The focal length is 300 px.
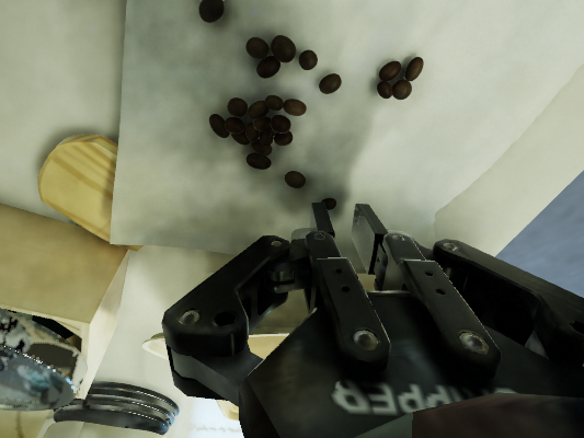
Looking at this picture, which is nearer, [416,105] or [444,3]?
[444,3]

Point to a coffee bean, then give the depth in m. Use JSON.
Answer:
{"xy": [277, 45], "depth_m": 0.121}

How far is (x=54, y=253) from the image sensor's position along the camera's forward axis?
17.2 centimetres

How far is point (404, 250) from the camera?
0.119 metres

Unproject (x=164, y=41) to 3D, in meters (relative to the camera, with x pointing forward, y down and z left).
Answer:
(0.121, -0.073, 0.052)

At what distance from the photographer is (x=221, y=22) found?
12.0 centimetres

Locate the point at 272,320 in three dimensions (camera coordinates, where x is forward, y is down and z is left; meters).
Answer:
(0.151, 0.050, 0.010)

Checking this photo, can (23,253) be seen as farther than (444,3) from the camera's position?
Yes

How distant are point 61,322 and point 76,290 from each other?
0.018 meters

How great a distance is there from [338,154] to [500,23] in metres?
0.081

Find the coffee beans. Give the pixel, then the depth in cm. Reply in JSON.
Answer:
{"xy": [414, 71], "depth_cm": 13.1}

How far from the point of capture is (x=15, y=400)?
0.594 ft

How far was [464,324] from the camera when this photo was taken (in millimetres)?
79

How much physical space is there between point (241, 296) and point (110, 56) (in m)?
0.118

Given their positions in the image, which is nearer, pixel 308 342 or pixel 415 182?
pixel 308 342

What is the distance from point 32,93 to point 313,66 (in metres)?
0.132

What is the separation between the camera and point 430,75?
13.7 centimetres

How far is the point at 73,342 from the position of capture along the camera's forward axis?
25.1cm

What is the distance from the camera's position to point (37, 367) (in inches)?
6.01
